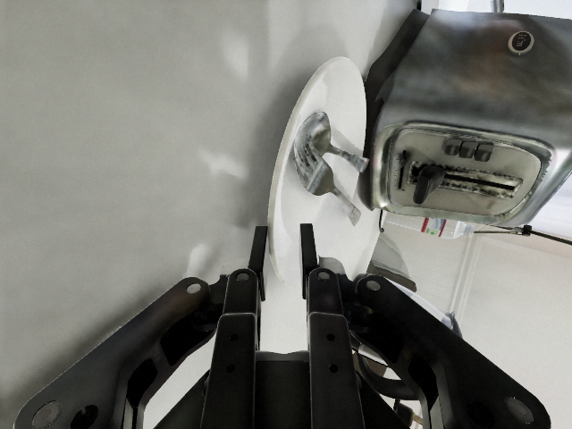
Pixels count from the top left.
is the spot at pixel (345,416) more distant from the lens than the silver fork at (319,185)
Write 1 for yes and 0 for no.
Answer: 0
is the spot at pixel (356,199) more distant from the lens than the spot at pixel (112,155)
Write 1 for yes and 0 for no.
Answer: 1
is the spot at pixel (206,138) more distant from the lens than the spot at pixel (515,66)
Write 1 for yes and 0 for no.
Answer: 0
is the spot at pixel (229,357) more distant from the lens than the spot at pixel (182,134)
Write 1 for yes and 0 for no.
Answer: 0
